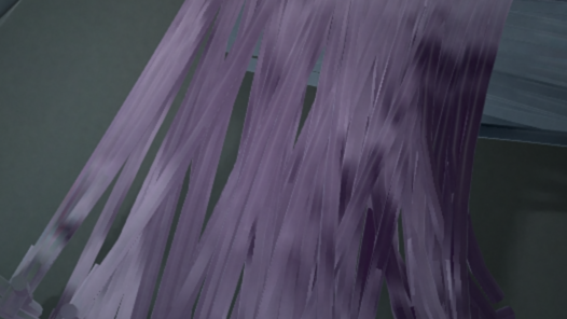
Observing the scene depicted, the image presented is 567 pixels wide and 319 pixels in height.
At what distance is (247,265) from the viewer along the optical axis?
0.887 feet

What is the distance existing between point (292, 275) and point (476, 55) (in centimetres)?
5.6

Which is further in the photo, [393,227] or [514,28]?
[514,28]

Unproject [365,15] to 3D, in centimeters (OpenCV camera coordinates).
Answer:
(1.6, -2.8, 28.5)

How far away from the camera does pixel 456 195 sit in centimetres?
26.5

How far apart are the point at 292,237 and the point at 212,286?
1.7 cm

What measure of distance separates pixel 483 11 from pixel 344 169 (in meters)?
0.042

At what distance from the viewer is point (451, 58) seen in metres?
0.283

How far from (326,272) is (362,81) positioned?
0.041m

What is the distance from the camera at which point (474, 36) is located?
0.281 meters

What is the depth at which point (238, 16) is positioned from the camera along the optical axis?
31.7cm

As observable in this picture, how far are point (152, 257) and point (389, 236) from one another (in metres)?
0.047

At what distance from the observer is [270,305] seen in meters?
0.263

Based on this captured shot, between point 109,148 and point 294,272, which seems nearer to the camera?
point 294,272

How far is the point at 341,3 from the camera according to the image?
28.8 cm

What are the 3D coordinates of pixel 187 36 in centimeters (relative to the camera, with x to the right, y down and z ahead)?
(-2.0, -2.5, 29.9)

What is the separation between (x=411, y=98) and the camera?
276 millimetres

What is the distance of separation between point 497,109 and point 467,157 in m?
0.041

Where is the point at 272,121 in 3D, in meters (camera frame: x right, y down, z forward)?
(-0.002, -0.007, 0.274)

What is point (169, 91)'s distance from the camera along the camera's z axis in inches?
11.57
